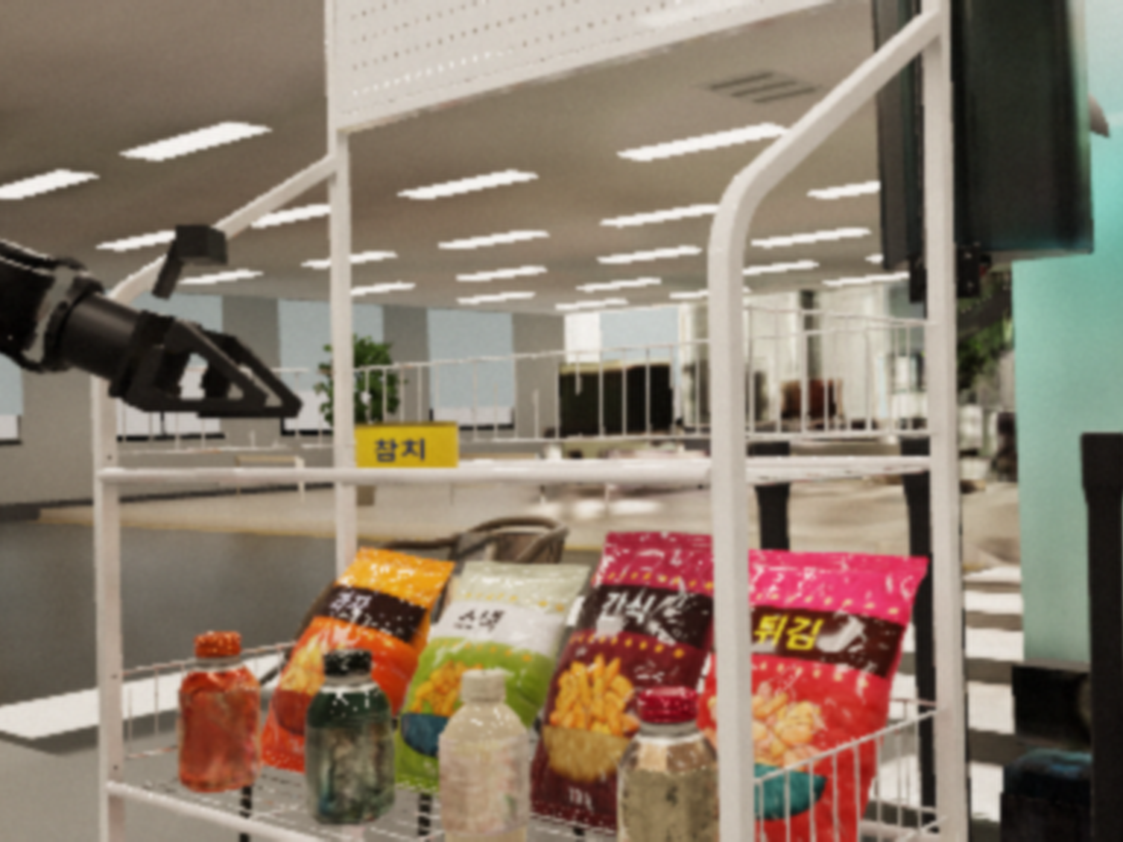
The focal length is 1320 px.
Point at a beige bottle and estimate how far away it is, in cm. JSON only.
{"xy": [489, 787], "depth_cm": 90.9}
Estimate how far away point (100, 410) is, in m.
1.133
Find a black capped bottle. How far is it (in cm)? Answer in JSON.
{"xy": [352, 782], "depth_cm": 100.2}
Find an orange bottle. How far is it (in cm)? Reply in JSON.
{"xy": [209, 741], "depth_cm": 110.7}
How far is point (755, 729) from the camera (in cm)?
91.0
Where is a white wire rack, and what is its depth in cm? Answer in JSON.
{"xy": [726, 442], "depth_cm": 72.0}
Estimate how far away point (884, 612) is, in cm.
92.0
